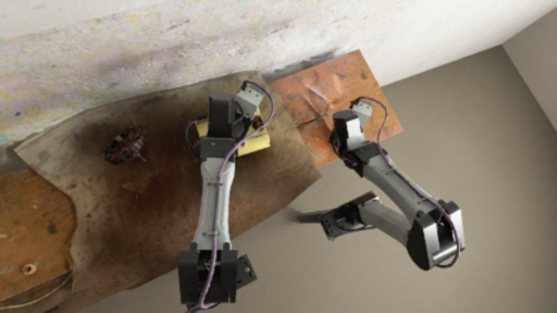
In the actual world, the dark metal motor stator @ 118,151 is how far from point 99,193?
About 0.17 meters.
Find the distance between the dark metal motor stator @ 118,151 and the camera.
About 0.81 meters.
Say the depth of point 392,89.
About 1.96 meters.
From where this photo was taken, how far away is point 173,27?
About 0.69 meters.
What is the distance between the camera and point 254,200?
About 0.95 meters.
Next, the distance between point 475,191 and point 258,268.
About 1.44 meters.
